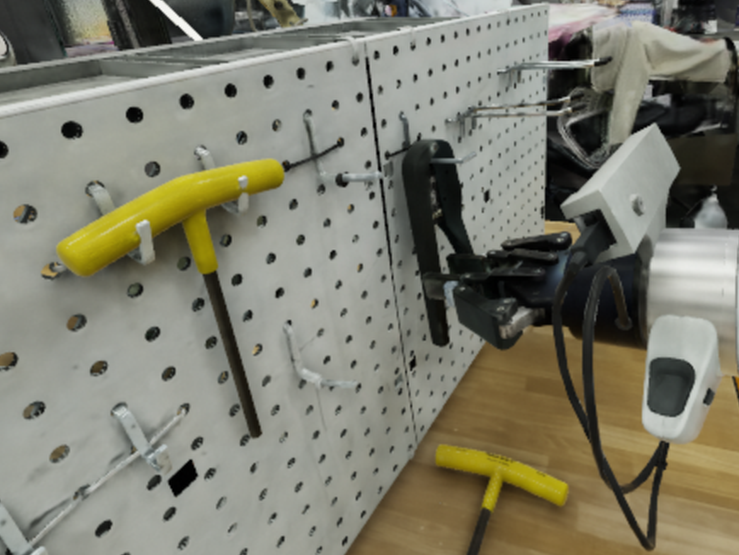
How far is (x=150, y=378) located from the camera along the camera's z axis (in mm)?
272

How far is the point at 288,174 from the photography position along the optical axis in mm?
306

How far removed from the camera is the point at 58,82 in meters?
0.377

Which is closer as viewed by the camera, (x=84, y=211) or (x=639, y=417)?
(x=84, y=211)

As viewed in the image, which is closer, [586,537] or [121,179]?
[121,179]

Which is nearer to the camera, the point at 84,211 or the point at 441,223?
the point at 84,211

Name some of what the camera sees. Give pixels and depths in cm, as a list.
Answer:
- double wire hook (458,118): 44.2 cm
- black pliers (423,177): 37.9 cm

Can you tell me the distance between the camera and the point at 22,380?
0.227 meters

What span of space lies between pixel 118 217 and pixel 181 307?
2.79 inches

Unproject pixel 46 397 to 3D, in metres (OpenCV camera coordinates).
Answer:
(-0.125, 0.044, 0.236)

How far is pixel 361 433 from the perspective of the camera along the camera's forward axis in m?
0.445

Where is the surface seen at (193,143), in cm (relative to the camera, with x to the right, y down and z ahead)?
(-8.2, -6.9, 25.3)

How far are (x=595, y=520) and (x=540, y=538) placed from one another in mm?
53

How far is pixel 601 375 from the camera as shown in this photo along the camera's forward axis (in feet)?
1.870

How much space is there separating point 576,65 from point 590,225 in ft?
1.066

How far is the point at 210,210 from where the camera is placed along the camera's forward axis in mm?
271

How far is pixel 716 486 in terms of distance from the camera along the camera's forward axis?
1.434ft
